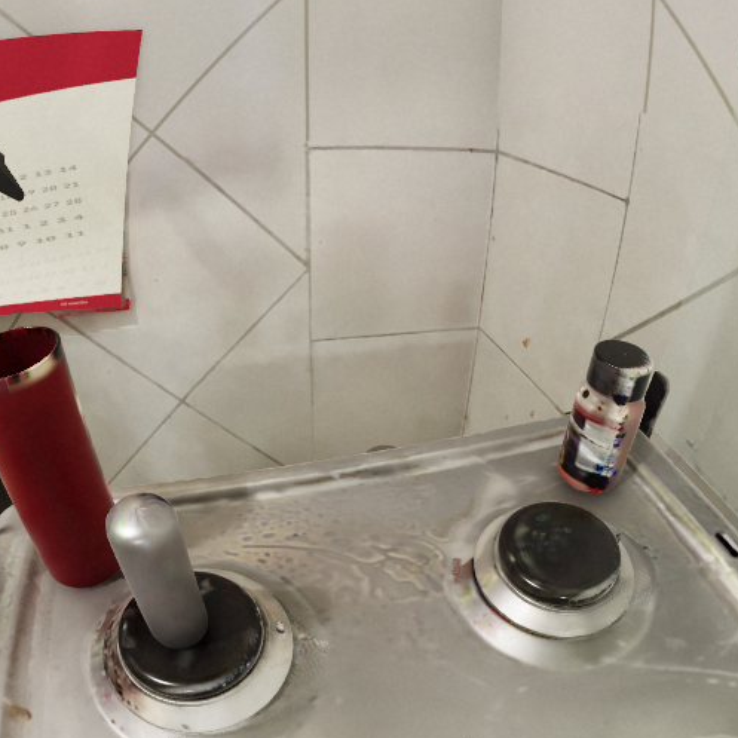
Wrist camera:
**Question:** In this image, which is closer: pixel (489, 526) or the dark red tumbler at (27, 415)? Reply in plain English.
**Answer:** Closer: the dark red tumbler at (27, 415)

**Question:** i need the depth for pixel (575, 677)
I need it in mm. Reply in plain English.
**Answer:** I'd say 246 mm.

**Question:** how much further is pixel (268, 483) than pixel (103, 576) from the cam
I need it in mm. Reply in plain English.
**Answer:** Pixel (268, 483) is farther by 82 mm.

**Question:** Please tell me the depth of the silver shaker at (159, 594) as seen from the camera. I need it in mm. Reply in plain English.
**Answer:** Approximately 198 mm.

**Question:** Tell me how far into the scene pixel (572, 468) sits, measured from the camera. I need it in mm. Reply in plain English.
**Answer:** Looks like 368 mm.

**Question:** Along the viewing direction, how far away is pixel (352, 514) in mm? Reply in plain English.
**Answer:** About 352 mm.

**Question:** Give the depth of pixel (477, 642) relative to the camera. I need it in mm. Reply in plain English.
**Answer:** 269 mm from the camera.

